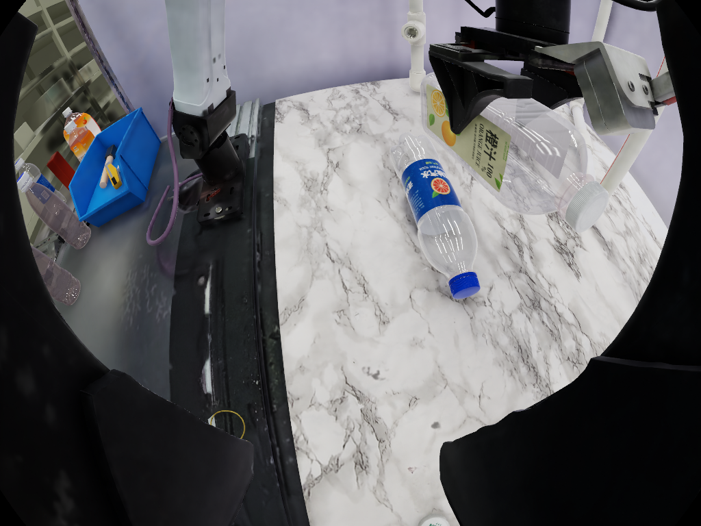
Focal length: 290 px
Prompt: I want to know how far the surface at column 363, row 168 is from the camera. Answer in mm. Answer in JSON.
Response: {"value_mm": 414}

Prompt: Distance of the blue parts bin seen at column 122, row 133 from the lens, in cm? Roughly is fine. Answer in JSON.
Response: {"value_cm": 48}

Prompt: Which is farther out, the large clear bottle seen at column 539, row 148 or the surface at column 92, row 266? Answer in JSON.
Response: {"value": "surface at column 92, row 266"}

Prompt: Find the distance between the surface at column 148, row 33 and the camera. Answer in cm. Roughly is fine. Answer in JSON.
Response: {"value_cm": 36}

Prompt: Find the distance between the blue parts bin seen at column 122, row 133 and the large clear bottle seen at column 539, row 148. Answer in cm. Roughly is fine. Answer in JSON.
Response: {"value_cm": 77}

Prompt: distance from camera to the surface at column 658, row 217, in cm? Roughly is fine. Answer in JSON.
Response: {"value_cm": 32}

